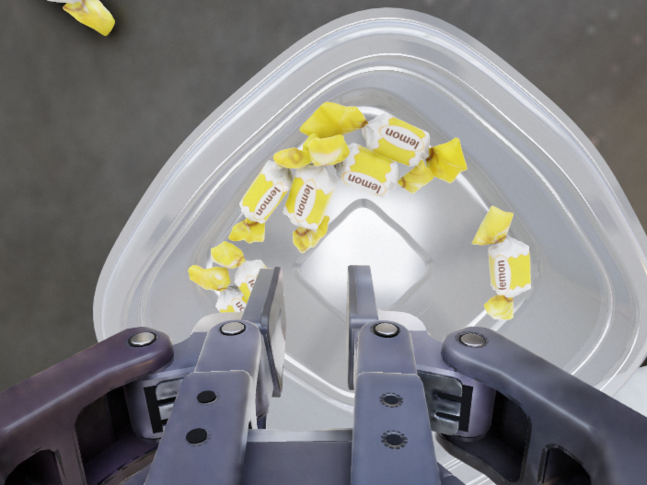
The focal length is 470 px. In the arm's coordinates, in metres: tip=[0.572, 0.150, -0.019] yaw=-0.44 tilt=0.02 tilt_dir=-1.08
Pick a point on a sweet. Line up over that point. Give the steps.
Sweet: pixel (315, 177)
Spot straight below the gripper: (315, 241)
Gap right in the picture ≈ 0.000 m
Gap up in the picture ≈ 0.030 m
Picture right, in the arm's axes = (cos(yaw), sin(yaw)) = (cos(-0.44), sin(-0.44)) = (0.905, -0.426)
Picture up, in the arm's axes = (-sin(yaw), cos(yaw)) = (0.426, 0.905)
Move = gap right × picture right + gap up × picture up = 0.000 × (0.905, -0.426) + 0.030 × (0.426, 0.905) = (0.013, 0.027) m
New position = tip + move = (0.572, 0.150) + (0.013, 0.027) = (0.585, 0.177) m
Length of the move = √(0.013² + 0.027²) = 0.030 m
Lined up to begin with (within 0.02 m)? 0.030 ≥ 0.02, so no
